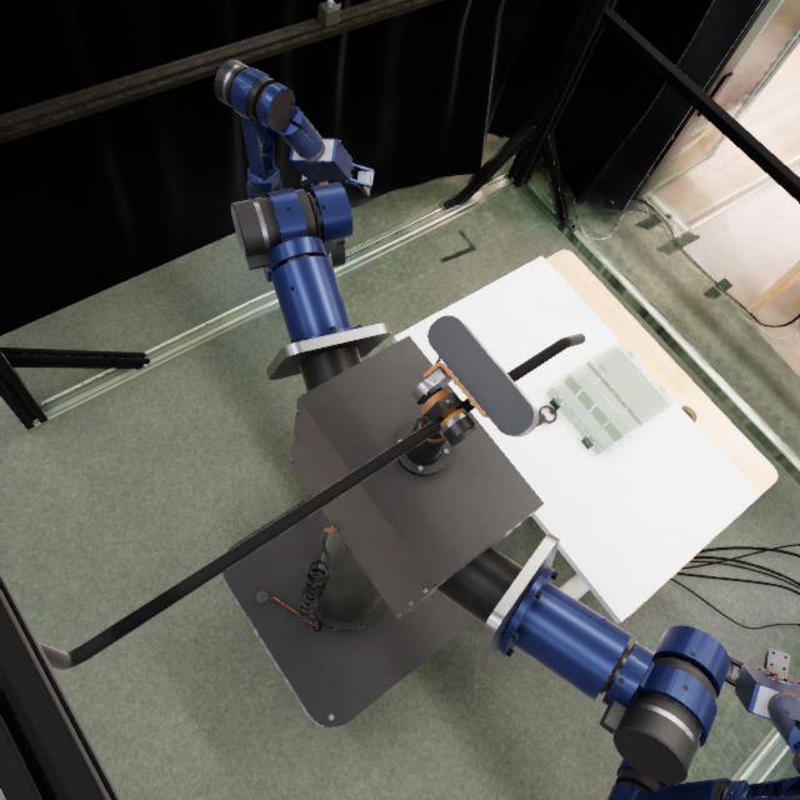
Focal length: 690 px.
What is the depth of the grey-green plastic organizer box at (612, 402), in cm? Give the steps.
Physical size ≈ 19.9 cm
Opposite edges: (581, 365), (634, 429)
Size in the image = sqrt((634 - 581)^2 + (429 - 365)^2) = 83 px
Depth = focal length * physical size / size in the image = 690 * 19.9 / 83 = 165.4 cm
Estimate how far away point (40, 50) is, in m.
1.436
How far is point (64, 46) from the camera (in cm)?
144.0
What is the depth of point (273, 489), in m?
2.132
